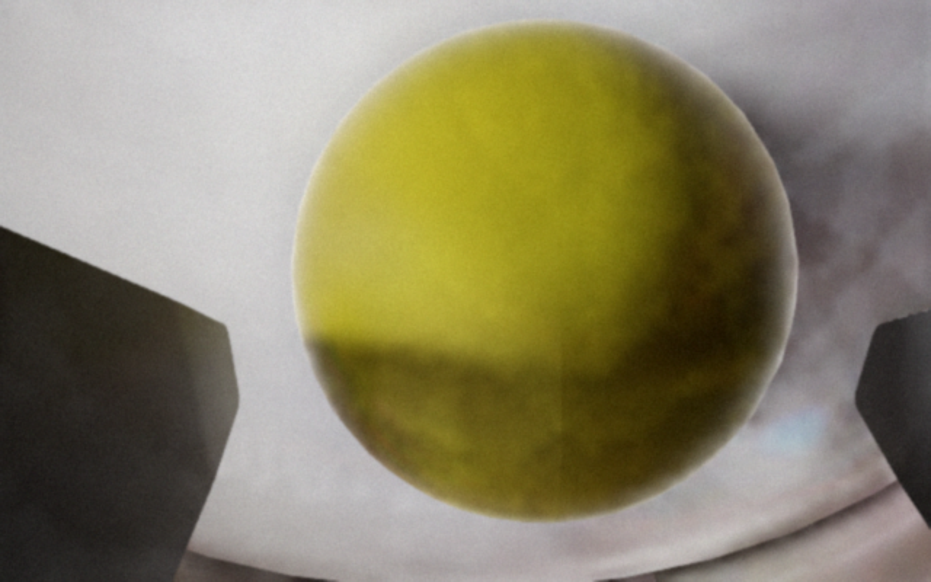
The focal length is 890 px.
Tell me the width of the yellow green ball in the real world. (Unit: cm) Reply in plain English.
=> Somewhere near 5.4 cm.
